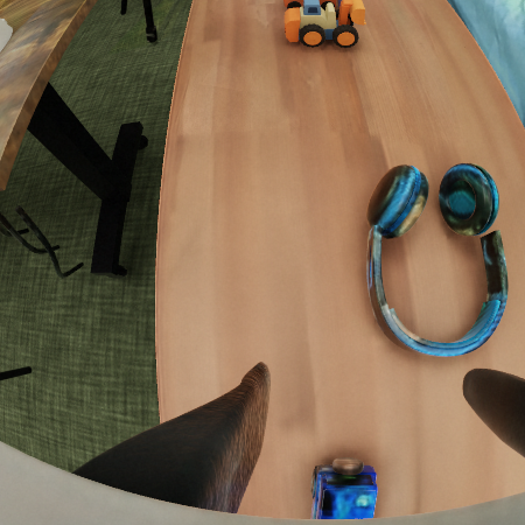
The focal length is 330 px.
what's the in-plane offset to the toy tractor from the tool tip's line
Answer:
0.5 centimeters left, 34.9 centimeters up
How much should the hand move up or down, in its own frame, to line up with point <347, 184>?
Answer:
12.4 centimeters up
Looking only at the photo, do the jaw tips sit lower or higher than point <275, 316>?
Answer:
lower
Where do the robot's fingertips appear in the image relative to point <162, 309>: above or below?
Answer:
below
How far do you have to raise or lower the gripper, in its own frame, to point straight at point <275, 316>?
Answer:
0.3 centimeters up
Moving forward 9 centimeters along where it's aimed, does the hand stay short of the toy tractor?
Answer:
yes
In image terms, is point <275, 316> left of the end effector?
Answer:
yes
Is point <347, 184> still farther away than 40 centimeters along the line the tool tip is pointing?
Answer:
no
